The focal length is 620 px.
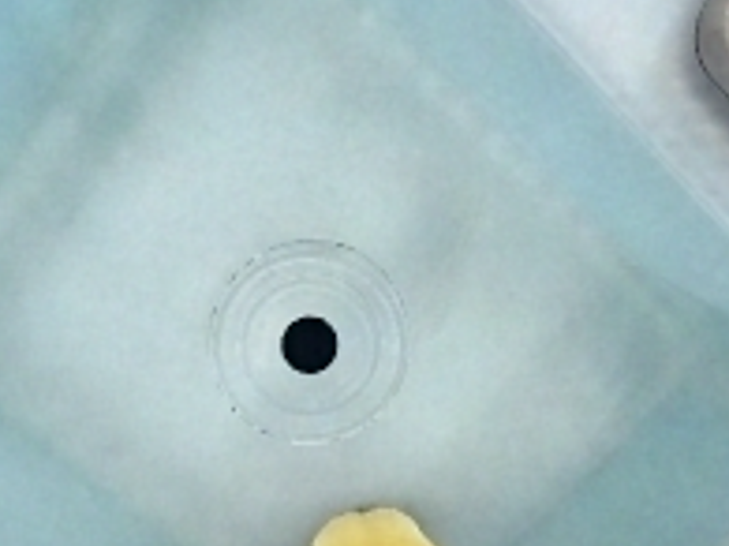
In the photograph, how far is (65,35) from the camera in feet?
0.537

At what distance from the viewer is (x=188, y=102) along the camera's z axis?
181mm

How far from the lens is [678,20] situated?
0.424 ft

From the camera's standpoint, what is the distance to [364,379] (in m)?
0.191

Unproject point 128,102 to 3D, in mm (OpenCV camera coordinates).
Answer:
(-66, -44, 180)

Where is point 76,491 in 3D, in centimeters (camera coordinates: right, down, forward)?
(-8.7, 6.6, 17.0)

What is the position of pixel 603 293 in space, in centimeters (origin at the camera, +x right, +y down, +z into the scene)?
(7.1, 0.9, 19.2)

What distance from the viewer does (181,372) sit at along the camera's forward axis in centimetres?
18.5

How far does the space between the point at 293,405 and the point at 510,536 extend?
0.085 metres

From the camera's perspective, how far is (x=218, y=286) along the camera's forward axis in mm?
184

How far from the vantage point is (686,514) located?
0.156m

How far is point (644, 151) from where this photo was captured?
0.135 m

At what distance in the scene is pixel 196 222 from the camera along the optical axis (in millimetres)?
183

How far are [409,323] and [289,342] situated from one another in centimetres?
4.5

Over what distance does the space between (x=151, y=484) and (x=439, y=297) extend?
4.29 inches
